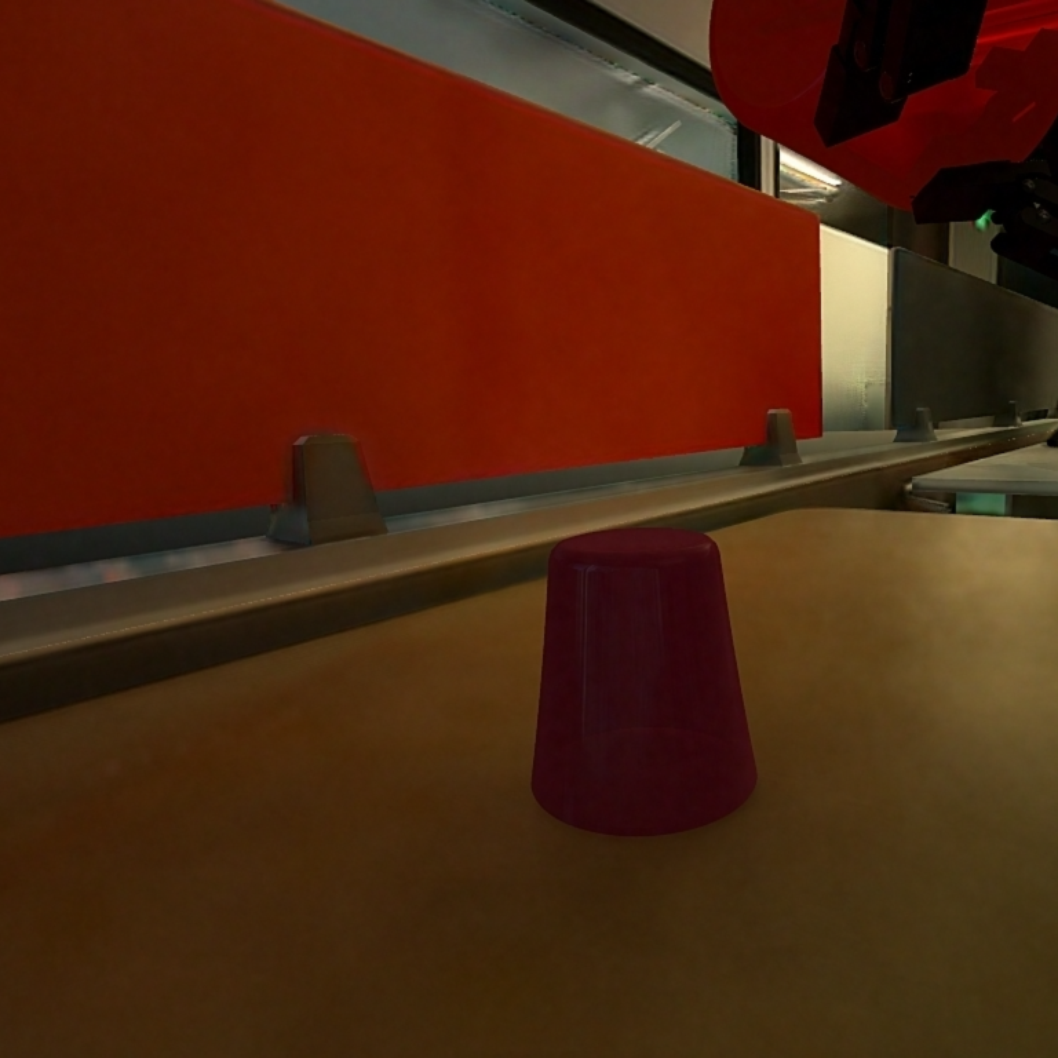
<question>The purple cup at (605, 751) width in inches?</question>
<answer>Roughly 2.4 inches.</answer>
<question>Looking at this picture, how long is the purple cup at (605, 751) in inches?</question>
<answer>Around 3.8 inches long.</answer>
